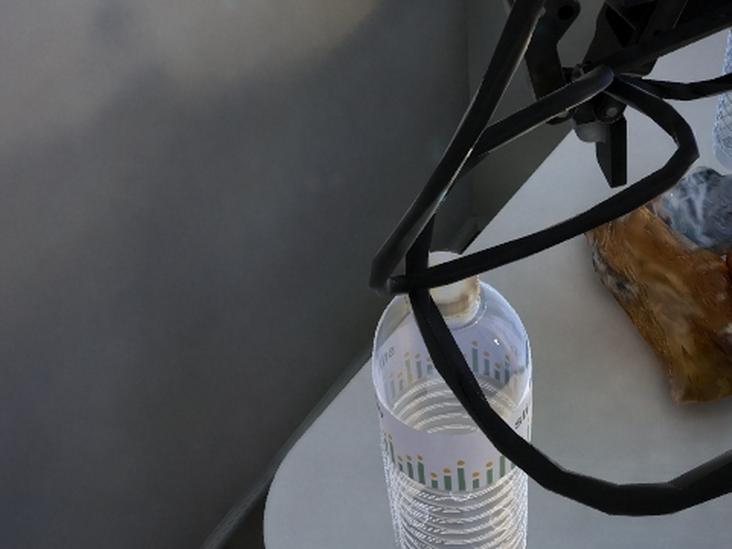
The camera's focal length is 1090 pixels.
Identify the one closer to the camera: the spot at pixel column 363, row 321 or the spot at pixel column 237, row 304. Use a full sentence.
Of the spot at pixel column 363, row 321 and the spot at pixel column 237, row 304, the shallower in depth is the spot at pixel column 237, row 304.
Identify the one closer to the camera: the spot at pixel column 224, row 513 or the spot at pixel column 700, row 37. Use a full sentence.
Of the spot at pixel column 224, row 513 and the spot at pixel column 700, row 37, the shallower in depth is the spot at pixel column 700, row 37.
Identify the one closer to the camera: the spot at pixel column 449, row 290 or the spot at pixel column 493, row 128. Use a full sentence.
Of the spot at pixel column 449, row 290 and the spot at pixel column 493, row 128, the shallower in depth is the spot at pixel column 493, row 128.
At what distance from the camera does the spot at pixel column 353, row 98 appear in m? Use a full sentence.
The estimated depth of the spot at pixel column 353, row 98 from the camera is 1.31 m.
How long would a straight line from the spot at pixel column 449, row 290 to the spot at pixel column 700, row 37 be in m? Use a full sentence.
A string stretched from the spot at pixel column 449, row 290 to the spot at pixel column 700, row 37 would measure 0.15 m.
